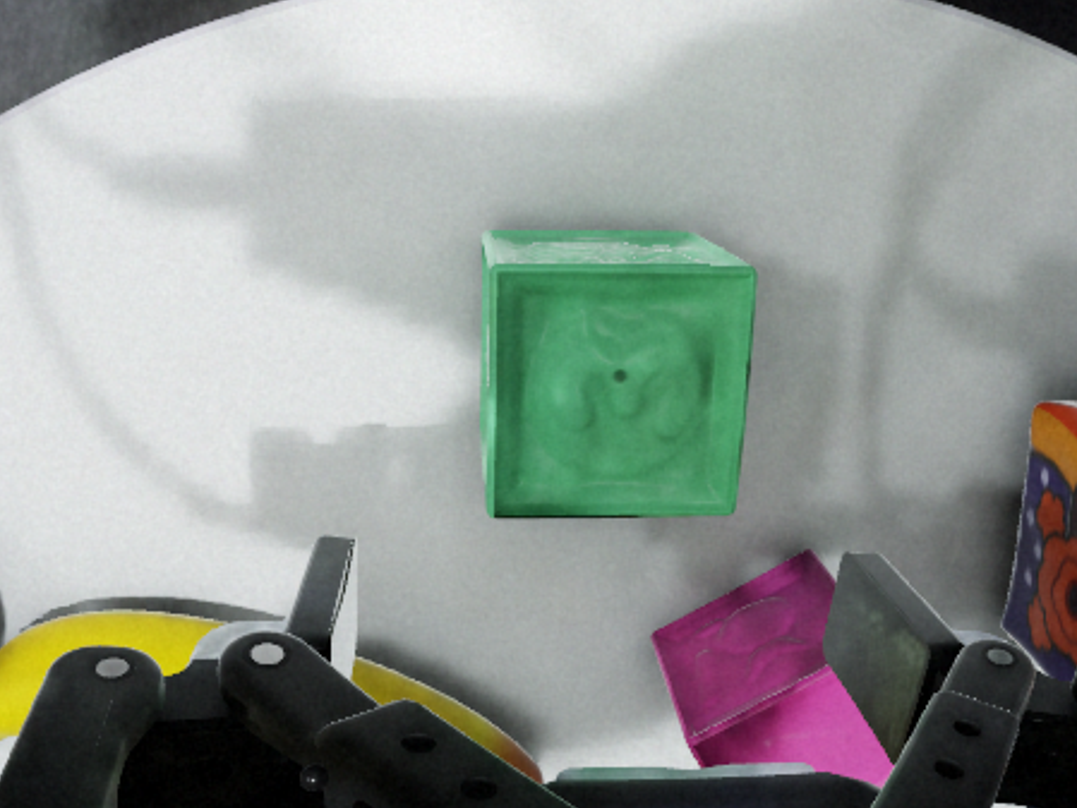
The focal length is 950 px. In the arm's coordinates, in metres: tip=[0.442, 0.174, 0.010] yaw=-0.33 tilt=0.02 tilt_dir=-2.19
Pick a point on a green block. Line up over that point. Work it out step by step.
Green block: pixel (586, 365)
Spot straight below the gripper: (578, 504)
Gap right in the image ~ -0.001 m
Gap up in the image ~ 0.030 m
Image right, in the arm's axes = (cos(yaw), sin(yaw)) = (cos(-0.33), sin(-0.33)) = (0.946, -0.324)
Image up, in the arm's axes = (-sin(yaw), cos(yaw)) = (0.324, 0.946)
Move = gap right * image right + gap up * image up = -0.001 * (0.946, -0.324) + 0.030 * (0.324, 0.946) = (0.009, 0.029) m
Goal = tip + move = (0.442, 0.174) + (0.009, 0.029) = (0.451, 0.203) m
Length of the move = sqrt(0.009**2 + 0.029**2) = 0.030 m
Lined up already (within 0.02 m)? 0.030 >= 0.02, so no
